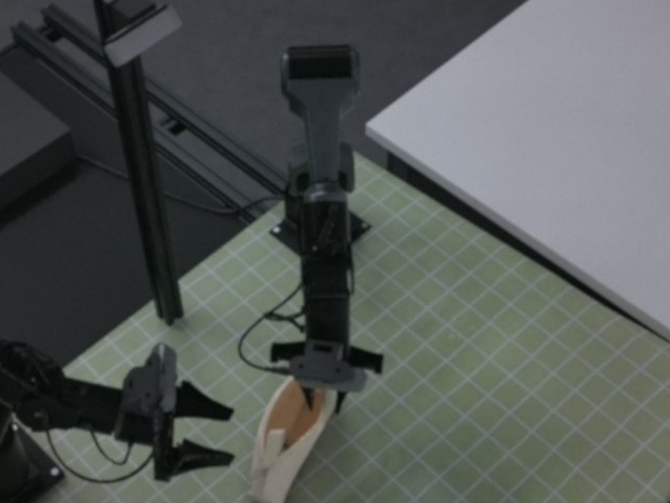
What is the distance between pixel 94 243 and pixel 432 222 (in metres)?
0.546

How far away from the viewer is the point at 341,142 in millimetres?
1581

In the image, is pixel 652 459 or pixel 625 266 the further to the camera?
pixel 625 266

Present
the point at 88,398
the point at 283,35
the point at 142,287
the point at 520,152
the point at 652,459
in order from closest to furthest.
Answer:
the point at 88,398 → the point at 652,459 → the point at 142,287 → the point at 520,152 → the point at 283,35

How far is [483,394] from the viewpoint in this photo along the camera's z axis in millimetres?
1550

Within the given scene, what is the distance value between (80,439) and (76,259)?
344 millimetres

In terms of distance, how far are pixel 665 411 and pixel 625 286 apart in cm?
21.7

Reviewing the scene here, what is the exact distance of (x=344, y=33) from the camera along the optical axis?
315.5 centimetres

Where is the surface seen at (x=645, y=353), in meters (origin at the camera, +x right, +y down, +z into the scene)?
(0.448, 0.147, 1.595)

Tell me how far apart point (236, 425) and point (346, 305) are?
30.4 centimetres

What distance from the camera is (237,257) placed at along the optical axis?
169.6cm

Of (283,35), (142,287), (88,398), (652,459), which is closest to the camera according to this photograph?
(88,398)

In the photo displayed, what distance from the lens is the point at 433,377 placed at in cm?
156.6

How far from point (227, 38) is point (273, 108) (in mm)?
321

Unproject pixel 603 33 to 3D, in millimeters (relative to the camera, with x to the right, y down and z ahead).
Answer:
(493, -402, 2029)

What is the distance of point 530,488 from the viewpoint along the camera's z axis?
1.461 m

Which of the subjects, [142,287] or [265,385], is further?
[142,287]

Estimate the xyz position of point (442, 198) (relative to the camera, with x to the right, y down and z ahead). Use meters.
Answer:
(0.188, -0.093, 1.920)

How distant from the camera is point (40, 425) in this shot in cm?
123.1

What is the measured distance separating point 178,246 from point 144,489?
44.0 cm

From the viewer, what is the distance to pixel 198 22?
317.8cm

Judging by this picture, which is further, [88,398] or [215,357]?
[215,357]

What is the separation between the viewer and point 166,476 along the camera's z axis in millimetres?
1242
